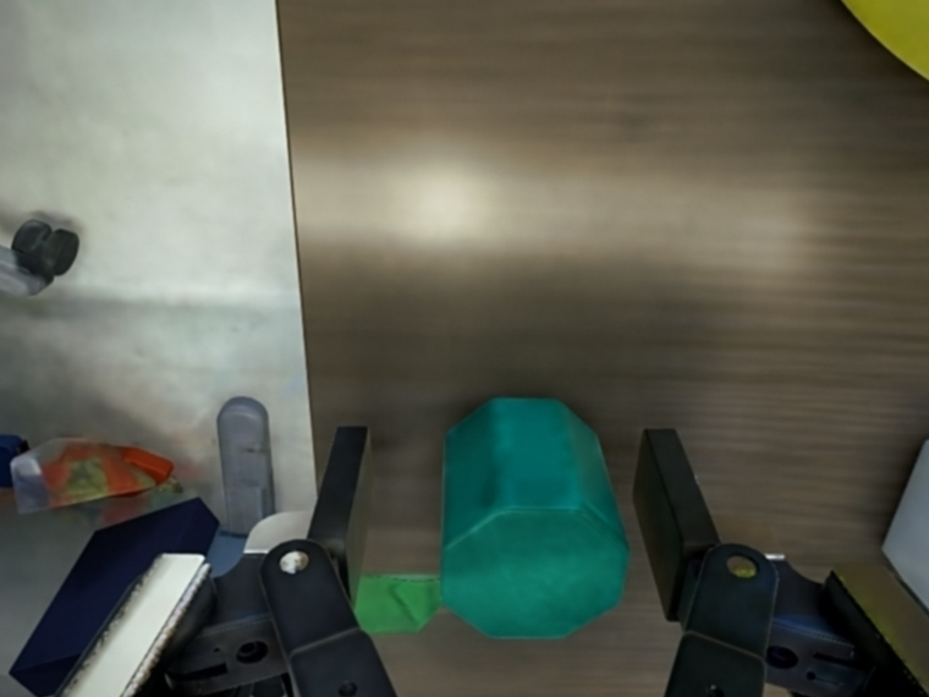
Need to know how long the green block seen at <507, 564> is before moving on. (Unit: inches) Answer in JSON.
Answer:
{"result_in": 2.1}
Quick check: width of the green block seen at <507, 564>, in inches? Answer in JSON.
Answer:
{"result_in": 1.5}
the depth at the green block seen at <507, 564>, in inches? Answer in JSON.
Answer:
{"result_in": 5.7}
